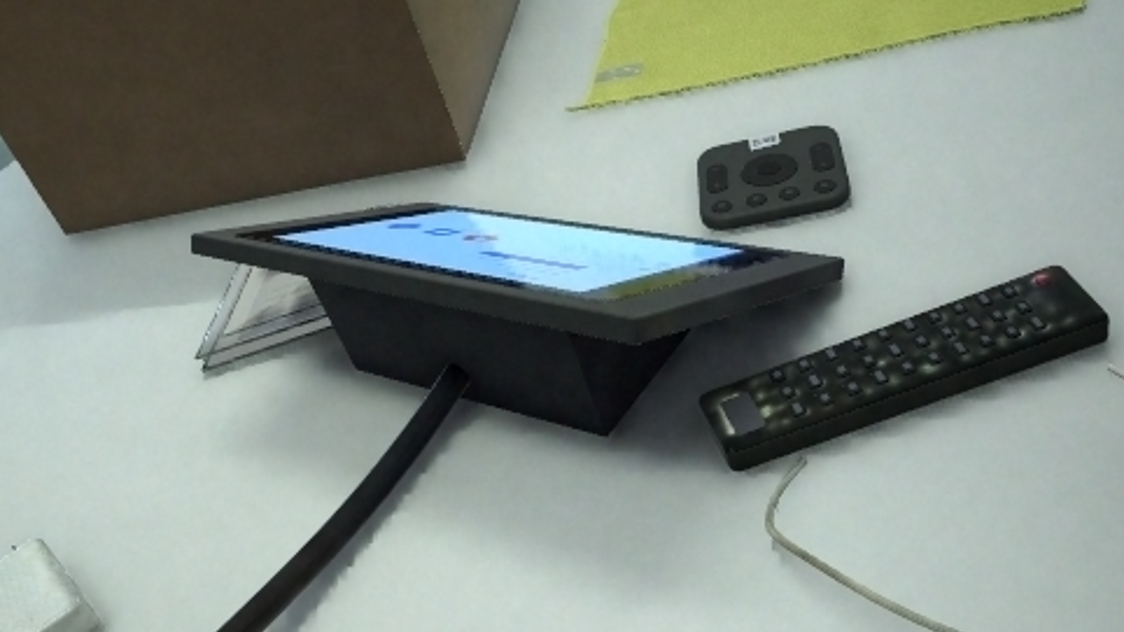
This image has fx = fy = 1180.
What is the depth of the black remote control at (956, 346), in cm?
52.4
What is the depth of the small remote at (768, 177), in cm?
66.4
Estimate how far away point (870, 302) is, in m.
0.60
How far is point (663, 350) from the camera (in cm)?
61.8
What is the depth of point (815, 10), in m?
0.85
